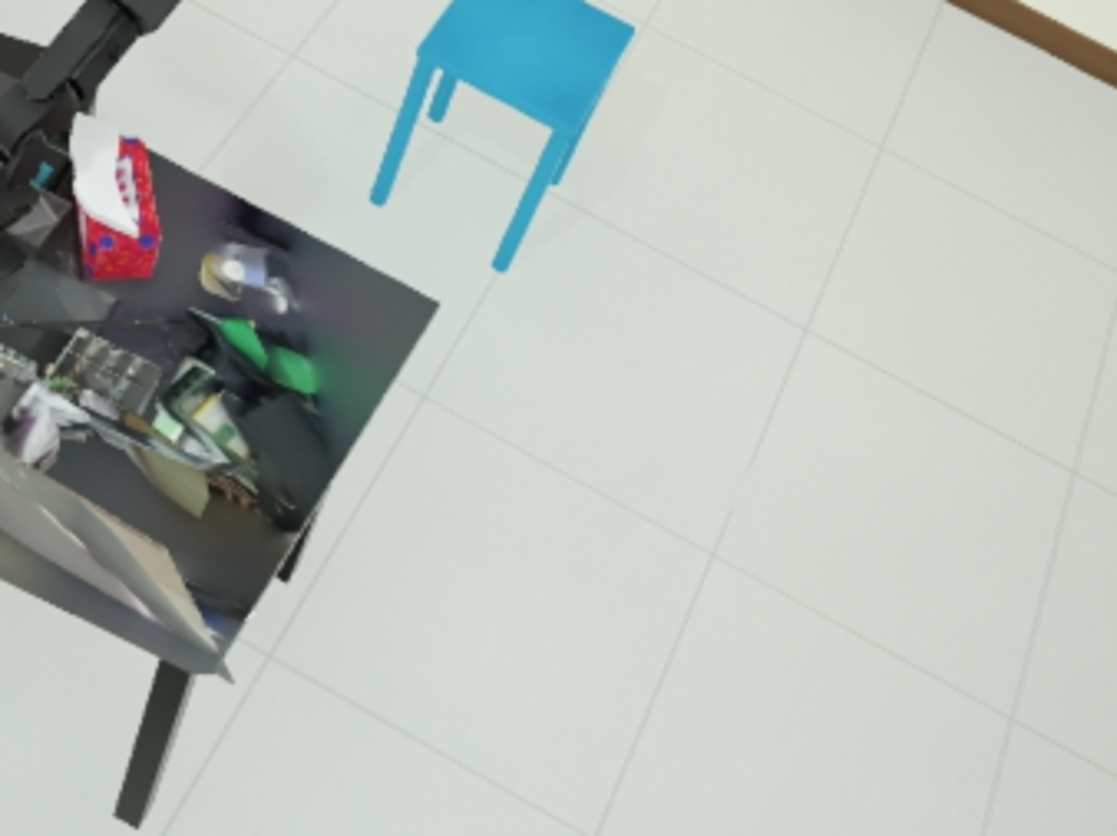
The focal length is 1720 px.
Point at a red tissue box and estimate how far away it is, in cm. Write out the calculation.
Pixel: (110, 160)
Edge pixels: (103, 122), (126, 277)
Span in pixels = sqrt((126 - 103)^2 + (277 - 122)^2) = 157 px
True span: about 21.2 cm
Depth = focal length * true span / span in pixels = 1720 * 21.2 / 157 = 232.3 cm
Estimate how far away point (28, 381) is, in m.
2.037
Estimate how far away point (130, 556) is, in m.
1.931
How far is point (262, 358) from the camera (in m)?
2.229
